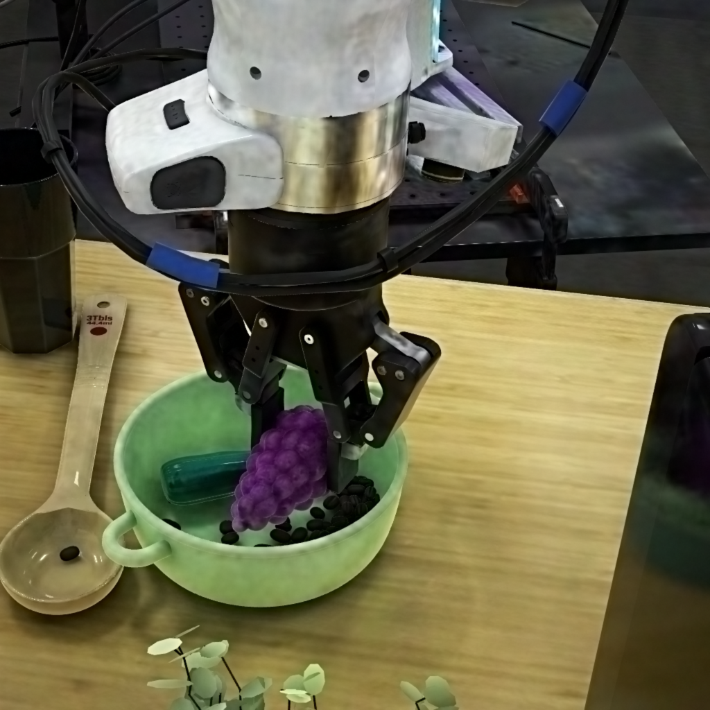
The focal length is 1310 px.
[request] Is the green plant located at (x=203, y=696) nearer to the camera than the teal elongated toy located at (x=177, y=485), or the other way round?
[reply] green plant
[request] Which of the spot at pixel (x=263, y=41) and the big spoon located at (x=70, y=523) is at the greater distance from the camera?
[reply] big spoon located at (x=70, y=523)
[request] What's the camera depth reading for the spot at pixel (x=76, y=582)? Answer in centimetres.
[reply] 68.4
